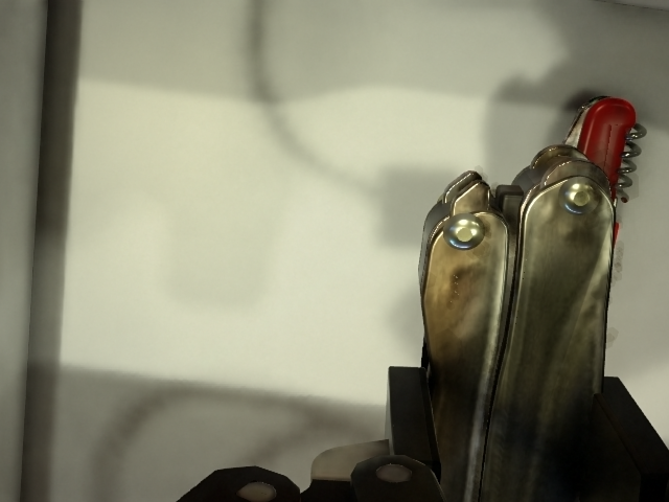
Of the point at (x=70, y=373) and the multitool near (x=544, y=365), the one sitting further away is the point at (x=70, y=373).
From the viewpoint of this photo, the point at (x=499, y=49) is 310mm away.
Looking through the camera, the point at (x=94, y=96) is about 312mm away.
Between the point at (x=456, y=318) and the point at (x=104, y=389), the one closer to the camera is the point at (x=456, y=318).
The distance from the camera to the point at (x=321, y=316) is 332mm.
